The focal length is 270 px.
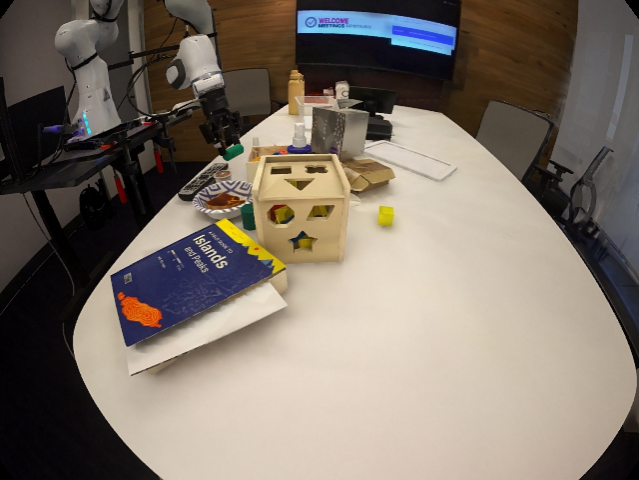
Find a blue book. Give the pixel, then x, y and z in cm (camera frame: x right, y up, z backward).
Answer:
[214, 257], at (-16.1, -2.7, -38.6)

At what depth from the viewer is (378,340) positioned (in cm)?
33.4

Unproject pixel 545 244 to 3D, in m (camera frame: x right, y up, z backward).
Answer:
(0.578, -0.011, -0.512)

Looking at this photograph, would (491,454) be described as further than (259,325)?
No

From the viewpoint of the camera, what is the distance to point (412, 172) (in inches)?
30.95

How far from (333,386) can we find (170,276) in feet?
0.89

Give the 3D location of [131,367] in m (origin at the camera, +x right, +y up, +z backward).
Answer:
(-0.216, -0.146, -0.229)

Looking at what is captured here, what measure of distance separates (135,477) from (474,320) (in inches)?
48.34

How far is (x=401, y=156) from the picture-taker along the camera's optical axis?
0.89 meters

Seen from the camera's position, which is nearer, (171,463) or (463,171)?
(171,463)

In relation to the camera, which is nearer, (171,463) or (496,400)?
(171,463)

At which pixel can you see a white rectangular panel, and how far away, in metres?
(387, 153), 0.899 metres

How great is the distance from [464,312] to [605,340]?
0.35 m

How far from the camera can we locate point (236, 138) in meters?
0.69

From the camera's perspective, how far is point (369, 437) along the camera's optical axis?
0.23 metres

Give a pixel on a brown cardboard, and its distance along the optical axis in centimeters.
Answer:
(361, 181), 61.3 centimeters

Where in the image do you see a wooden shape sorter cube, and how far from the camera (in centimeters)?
(327, 251), 44.0 centimeters

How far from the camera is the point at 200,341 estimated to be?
0.895 ft

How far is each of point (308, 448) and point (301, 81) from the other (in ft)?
5.03

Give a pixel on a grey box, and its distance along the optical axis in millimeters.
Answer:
(345, 129), 629 millimeters

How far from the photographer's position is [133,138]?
63.5 centimetres

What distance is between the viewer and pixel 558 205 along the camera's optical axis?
1.30 metres
